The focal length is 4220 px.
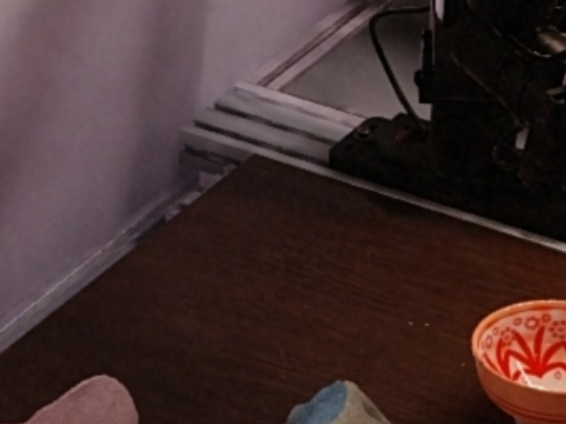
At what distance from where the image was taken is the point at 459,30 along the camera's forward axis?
2.632 meters

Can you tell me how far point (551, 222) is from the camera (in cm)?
296.8

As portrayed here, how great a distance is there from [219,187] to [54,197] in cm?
13.2

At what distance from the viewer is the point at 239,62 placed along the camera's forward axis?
3148 mm

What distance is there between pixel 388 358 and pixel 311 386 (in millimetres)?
64

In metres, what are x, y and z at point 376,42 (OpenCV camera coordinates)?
(0.068, -0.123, 3.073)

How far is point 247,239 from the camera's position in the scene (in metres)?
2.956

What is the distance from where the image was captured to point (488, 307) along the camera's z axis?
2887 mm

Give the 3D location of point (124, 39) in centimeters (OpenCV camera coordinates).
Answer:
(-11.2, -12.2, 297.9)

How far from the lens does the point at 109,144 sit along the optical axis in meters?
3.003

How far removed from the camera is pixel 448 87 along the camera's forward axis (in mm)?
2937

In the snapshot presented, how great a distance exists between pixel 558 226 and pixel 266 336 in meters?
0.248

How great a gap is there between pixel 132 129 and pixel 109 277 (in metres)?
0.162

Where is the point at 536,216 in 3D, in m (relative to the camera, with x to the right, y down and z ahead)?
(0.179, 0.003, 2.975)

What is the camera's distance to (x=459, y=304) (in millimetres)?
2890

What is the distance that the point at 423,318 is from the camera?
9.426 feet

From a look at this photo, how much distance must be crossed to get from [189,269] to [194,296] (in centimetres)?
3.6
